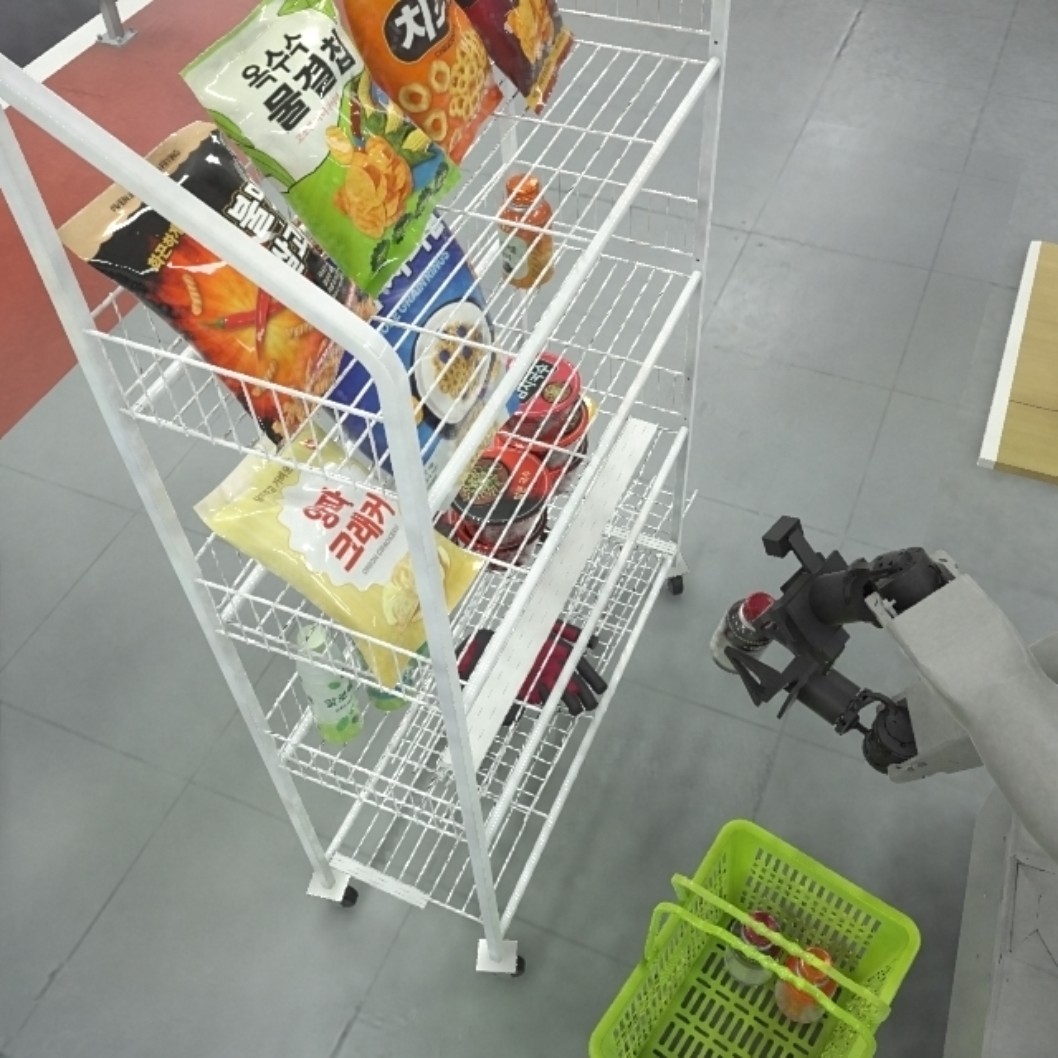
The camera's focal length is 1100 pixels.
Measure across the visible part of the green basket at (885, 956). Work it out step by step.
Actual size ~ 25.9 cm
Opposite edges: (649, 929), (875, 1043)
Size in pixels = sqrt((875 - 649)**2 + (1043 - 929)**2) = 253 px
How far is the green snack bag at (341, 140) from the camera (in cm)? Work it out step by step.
Actual size ~ 21.9 cm
Opposite edges: (241, 22), (423, 237)
Size in pixels = sqrt((423 - 241)**2 + (237 - 22)**2) = 282 px
Depth = focal length * actual size / size in pixels = 1100 * 21.9 / 282 = 85.4 cm
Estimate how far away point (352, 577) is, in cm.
96.1
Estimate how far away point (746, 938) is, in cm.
135.0
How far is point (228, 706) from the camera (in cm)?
172.9
